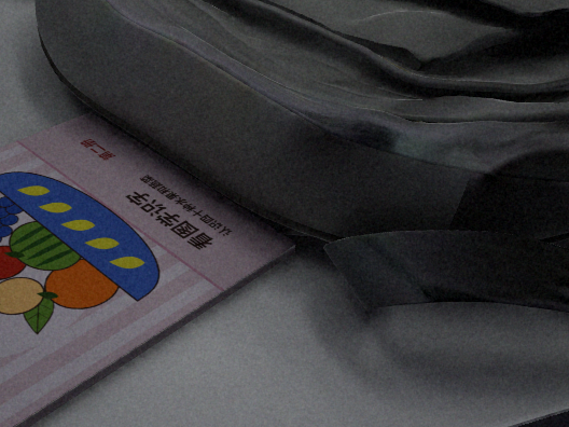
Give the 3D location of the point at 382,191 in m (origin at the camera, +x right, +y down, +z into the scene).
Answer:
(0.035, -0.008, 0.324)

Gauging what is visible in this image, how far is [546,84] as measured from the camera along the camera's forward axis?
1.224ft

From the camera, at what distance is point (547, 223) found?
1.107ft

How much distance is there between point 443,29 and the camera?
0.390 meters

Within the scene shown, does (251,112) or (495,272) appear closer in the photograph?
(495,272)

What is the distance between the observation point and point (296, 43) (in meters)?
0.391

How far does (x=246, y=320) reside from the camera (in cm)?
33.7

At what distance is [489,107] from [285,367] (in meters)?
0.120

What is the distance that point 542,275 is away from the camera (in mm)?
309

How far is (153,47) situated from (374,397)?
0.570ft

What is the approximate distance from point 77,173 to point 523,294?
200 mm

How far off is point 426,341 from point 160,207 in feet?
0.412

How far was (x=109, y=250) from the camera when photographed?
354mm

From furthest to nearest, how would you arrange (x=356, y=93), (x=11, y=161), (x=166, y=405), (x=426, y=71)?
1. (x=11, y=161)
2. (x=426, y=71)
3. (x=356, y=93)
4. (x=166, y=405)

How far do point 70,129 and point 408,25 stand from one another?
6.55 inches

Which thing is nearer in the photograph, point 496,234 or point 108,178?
point 496,234

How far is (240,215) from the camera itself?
37.9cm

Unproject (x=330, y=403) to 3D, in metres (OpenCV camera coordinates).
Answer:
(0.016, 0.066, 0.308)

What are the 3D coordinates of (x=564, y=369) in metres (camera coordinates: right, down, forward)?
(0.102, 0.057, 0.331)

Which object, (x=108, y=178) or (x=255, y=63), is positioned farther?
(x=108, y=178)

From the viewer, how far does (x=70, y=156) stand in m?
0.403

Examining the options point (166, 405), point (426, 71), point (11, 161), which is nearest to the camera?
point (166, 405)

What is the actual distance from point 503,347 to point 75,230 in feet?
0.575
